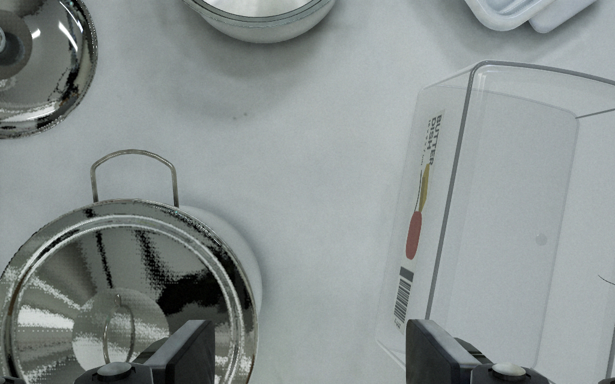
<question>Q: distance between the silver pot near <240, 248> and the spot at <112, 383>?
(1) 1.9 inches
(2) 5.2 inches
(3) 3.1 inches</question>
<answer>2</answer>
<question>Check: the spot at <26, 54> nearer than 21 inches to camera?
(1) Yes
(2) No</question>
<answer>1</answer>
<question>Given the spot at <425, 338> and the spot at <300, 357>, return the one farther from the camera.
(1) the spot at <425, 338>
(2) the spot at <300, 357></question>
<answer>2</answer>
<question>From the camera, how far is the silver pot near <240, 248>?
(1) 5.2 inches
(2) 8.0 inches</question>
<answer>2</answer>
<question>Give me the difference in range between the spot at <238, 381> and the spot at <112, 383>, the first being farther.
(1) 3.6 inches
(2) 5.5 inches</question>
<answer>1</answer>
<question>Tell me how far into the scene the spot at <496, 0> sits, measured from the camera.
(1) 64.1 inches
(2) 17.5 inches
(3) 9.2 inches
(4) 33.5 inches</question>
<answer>3</answer>
